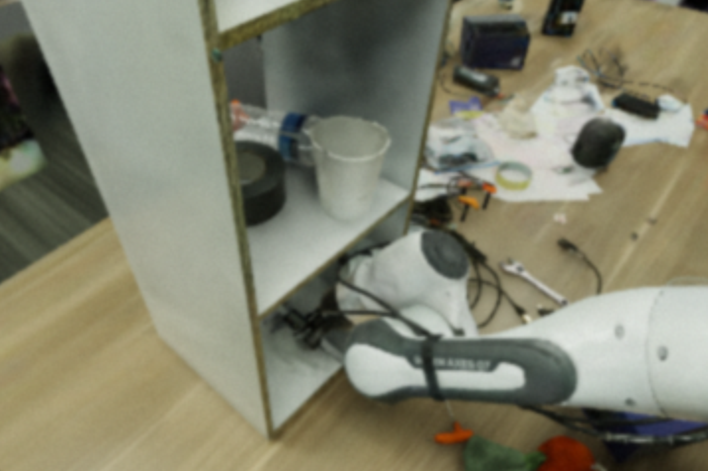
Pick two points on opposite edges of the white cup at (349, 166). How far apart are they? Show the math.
True size: about 13.0 cm
Edge pixels: (349, 117), (349, 223)
Apparent size = 223 - 117 = 106 px
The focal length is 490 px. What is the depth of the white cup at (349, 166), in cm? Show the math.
Distance = focal length * true size / apparent size = 490 * 13.0 / 106 = 60.1 cm
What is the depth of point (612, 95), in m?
1.439
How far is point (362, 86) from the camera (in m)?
0.629
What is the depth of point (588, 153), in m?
1.171
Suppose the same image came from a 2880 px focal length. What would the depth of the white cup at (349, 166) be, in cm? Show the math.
Distance = focal length * true size / apparent size = 2880 * 13.0 / 106 = 353.2 cm
